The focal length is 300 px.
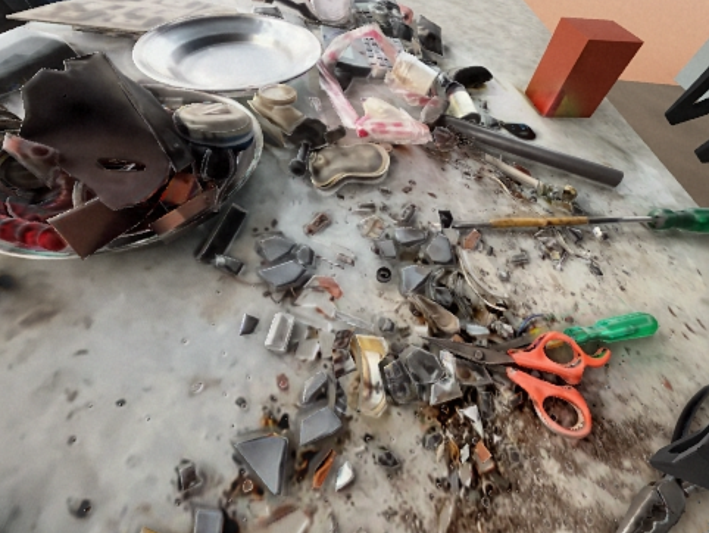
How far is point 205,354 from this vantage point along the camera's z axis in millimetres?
233

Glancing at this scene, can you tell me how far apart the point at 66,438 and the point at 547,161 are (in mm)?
480

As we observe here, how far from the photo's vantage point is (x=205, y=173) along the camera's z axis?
26.0cm

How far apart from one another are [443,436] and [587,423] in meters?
0.098

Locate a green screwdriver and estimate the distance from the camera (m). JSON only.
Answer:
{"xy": [649, 327], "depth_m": 0.216}

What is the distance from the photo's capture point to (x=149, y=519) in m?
0.192

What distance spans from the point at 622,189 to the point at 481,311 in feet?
0.876

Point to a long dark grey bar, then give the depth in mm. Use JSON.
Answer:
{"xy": [436, 111], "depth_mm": 347}

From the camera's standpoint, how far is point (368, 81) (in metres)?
0.425

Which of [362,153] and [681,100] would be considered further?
[362,153]

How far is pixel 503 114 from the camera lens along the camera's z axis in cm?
39.0

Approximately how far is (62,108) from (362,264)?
0.267 m

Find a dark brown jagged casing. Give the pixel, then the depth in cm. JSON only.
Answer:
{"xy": [96, 93], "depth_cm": 24.1}

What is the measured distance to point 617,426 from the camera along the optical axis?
7.97 inches

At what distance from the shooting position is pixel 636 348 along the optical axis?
22.7cm

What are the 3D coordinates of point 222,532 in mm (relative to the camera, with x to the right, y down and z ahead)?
(-67, 140, 187)

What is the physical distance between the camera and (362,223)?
286mm

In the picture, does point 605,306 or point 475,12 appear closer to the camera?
point 605,306

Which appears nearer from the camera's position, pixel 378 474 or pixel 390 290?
pixel 378 474

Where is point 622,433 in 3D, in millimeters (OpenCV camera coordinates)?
(189, 114, 200)
